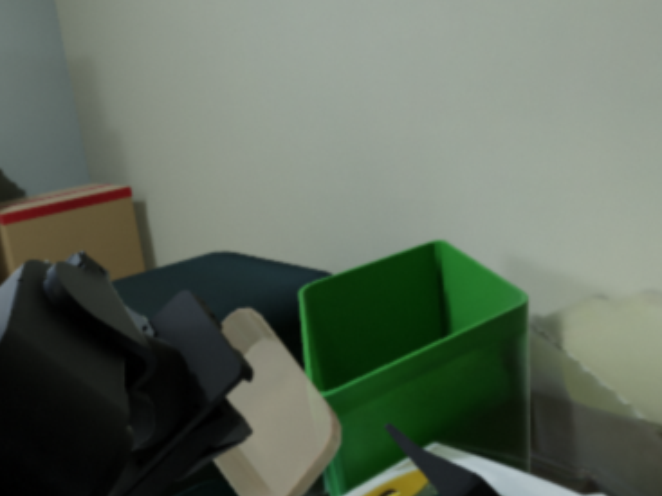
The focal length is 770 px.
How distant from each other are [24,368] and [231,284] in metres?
1.453

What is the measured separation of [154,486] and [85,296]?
128mm

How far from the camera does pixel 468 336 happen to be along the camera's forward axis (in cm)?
111.3

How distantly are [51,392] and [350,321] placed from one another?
125.3 centimetres

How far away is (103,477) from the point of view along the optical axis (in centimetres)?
28.2

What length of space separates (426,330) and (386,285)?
15.4 cm

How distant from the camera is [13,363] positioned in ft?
0.863

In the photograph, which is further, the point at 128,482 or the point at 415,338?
the point at 415,338

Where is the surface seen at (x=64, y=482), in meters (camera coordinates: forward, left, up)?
(0.269, 0.092, -0.081)

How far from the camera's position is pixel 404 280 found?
5.232 feet

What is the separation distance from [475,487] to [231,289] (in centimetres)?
132.6

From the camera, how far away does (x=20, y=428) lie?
0.260 m

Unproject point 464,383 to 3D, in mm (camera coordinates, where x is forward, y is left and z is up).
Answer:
(1125, -195, -198)

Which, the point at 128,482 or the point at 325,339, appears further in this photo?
the point at 325,339

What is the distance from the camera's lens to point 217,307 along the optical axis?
5.098ft

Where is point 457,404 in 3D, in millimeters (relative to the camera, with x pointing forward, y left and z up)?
(1122, -184, -229)

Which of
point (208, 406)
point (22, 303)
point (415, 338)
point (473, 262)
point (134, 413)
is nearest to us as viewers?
point (22, 303)

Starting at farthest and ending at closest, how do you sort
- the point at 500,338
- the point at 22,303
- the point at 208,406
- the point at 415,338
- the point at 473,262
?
the point at 415,338 → the point at 473,262 → the point at 500,338 → the point at 208,406 → the point at 22,303

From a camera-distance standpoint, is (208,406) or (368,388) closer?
(208,406)

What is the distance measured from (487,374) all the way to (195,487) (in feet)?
2.007

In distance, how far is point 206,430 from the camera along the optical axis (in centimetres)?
40.1

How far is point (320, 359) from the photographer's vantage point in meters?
1.453

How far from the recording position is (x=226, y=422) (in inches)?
15.89
